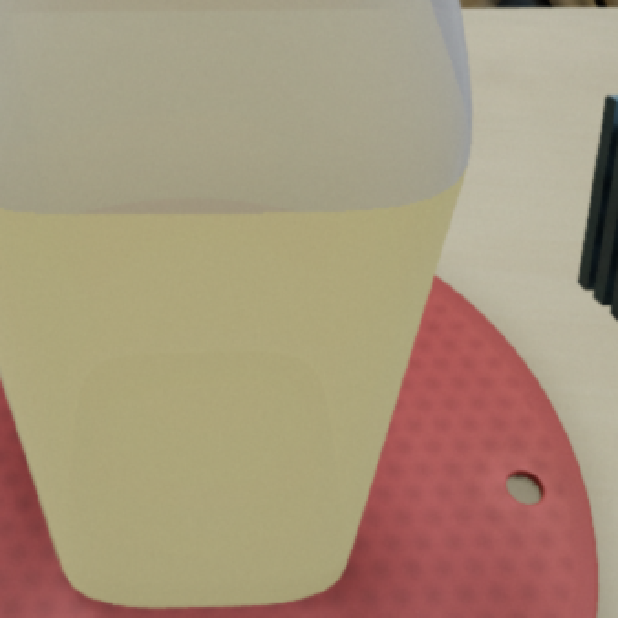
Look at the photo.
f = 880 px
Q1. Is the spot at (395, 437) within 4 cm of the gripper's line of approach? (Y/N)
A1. N

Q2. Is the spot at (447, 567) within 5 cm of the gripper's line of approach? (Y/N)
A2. N

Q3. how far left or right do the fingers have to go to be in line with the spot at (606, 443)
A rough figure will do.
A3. right 9 cm

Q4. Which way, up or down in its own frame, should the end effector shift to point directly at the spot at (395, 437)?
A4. down

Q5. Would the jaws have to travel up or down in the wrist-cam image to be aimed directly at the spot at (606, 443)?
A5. down

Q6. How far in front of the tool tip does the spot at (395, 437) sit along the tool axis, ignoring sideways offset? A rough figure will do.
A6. 7 cm

